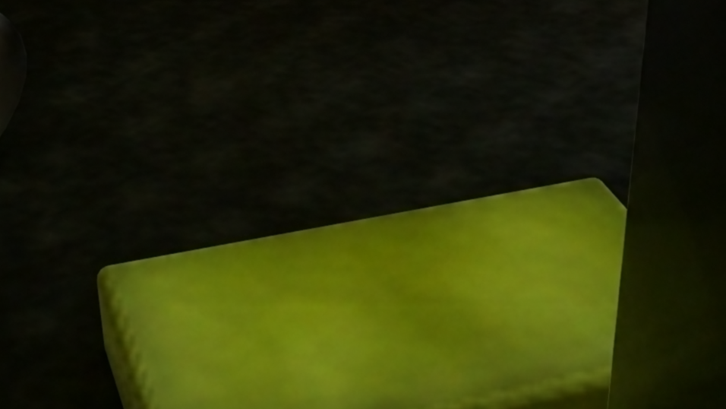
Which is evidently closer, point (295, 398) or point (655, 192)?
point (655, 192)

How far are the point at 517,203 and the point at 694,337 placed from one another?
0.671 feet

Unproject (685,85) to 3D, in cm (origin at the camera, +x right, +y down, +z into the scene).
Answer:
(2.8, -1.0, 13.2)

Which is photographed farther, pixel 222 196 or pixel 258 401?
pixel 222 196

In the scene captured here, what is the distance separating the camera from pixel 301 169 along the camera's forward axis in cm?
39.5

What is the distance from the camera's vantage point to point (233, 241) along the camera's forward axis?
36.7 cm

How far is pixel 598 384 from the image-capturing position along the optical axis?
28.7cm

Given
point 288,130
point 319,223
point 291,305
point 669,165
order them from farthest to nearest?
point 288,130, point 319,223, point 291,305, point 669,165

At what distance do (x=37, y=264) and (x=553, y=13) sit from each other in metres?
0.191

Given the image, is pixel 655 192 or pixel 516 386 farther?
pixel 516 386

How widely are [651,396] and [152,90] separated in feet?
0.987

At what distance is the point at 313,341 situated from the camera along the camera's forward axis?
29.6cm

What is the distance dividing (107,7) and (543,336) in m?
0.232

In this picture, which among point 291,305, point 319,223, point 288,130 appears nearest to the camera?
point 291,305

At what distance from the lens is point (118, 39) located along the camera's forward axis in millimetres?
461

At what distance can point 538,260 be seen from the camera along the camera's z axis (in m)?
0.319

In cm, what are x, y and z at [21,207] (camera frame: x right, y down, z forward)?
(-8.4, 0.1, 38.0)

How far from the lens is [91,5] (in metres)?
0.481

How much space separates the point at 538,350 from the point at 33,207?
0.146 metres

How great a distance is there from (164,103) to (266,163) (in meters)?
0.044

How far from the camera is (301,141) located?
1.337ft

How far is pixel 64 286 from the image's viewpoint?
0.351 metres

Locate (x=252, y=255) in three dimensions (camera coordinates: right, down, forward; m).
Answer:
(-0.023, 0.011, 0.321)
